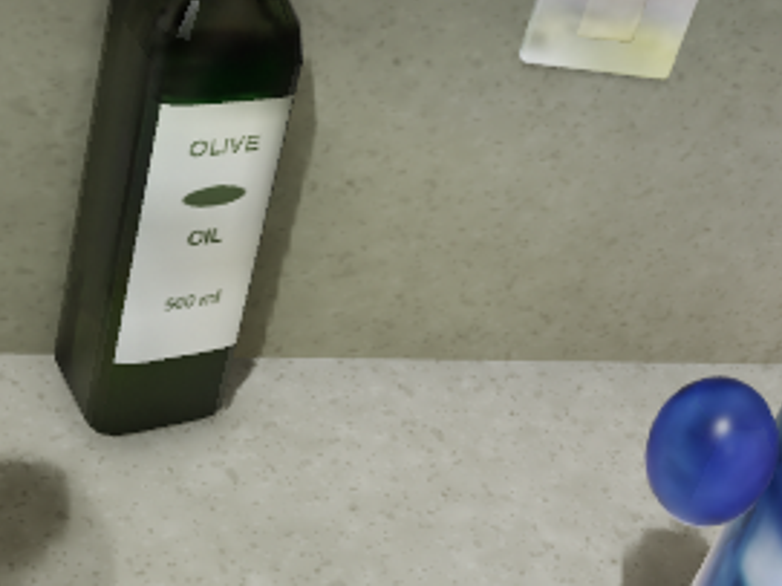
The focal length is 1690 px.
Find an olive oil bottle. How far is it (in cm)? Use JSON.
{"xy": [186, 269], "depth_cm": 65.2}
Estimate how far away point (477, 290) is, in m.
0.777
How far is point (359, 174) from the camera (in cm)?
71.5
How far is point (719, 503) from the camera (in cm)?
50.1
